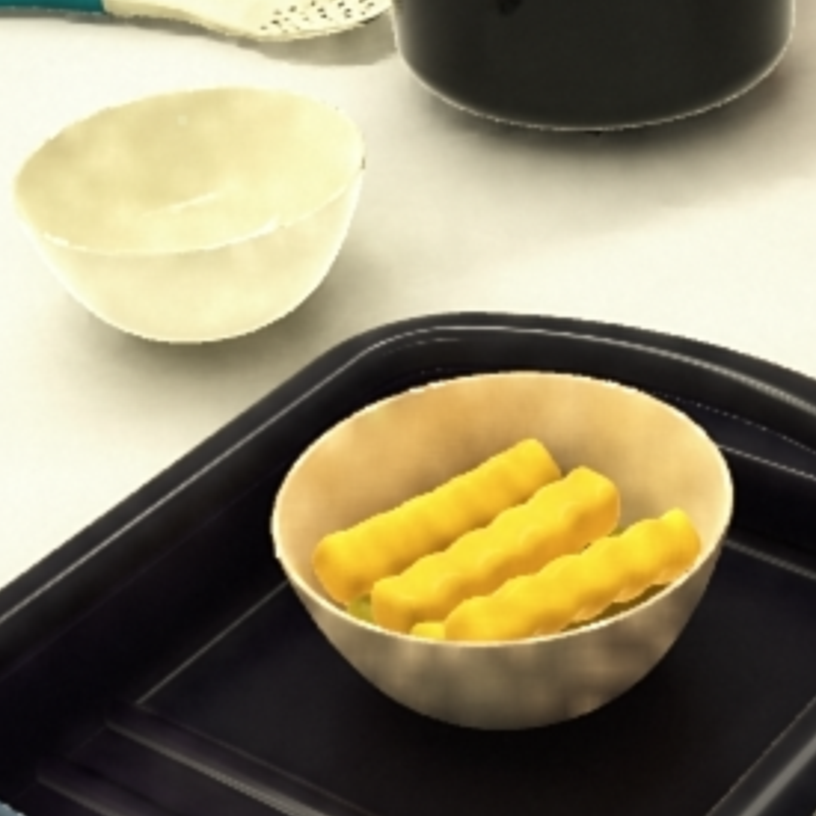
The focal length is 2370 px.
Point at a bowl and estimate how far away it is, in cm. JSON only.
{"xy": [247, 185], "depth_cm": 58.4}
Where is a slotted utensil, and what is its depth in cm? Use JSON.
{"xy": [277, 13], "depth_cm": 70.2}
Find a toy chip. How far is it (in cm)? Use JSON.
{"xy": [532, 609], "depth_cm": 39.9}
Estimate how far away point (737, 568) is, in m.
0.462
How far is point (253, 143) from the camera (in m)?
0.582
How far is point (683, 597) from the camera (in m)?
0.403
